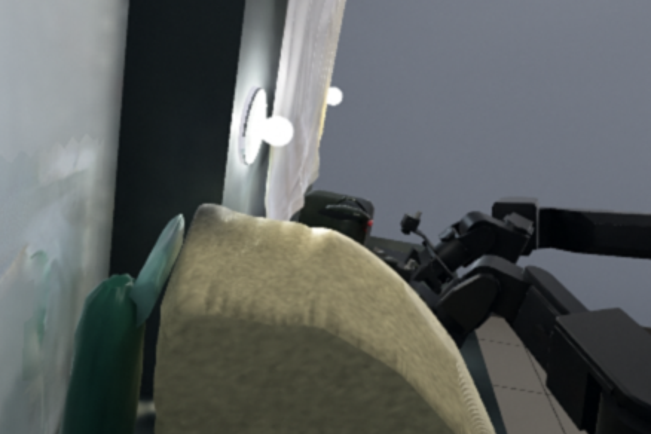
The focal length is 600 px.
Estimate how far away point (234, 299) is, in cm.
52.5
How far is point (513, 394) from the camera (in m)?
2.360
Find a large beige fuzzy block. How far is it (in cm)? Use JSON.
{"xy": [305, 433], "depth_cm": 52.9}
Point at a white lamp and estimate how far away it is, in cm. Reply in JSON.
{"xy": [247, 146], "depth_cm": 74.7}
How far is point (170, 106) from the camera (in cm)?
69.0
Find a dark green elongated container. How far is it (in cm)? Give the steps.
Pixel: (97, 344)
Edges: (72, 352), (142, 369)
Size in pixels = sqrt((142 - 72)^2 + (369 - 352)^2) = 72 px
Real size: about 7.1 cm
Depth = focal length * real size / size in pixels = 600 * 7.1 / 72 = 59.2 cm
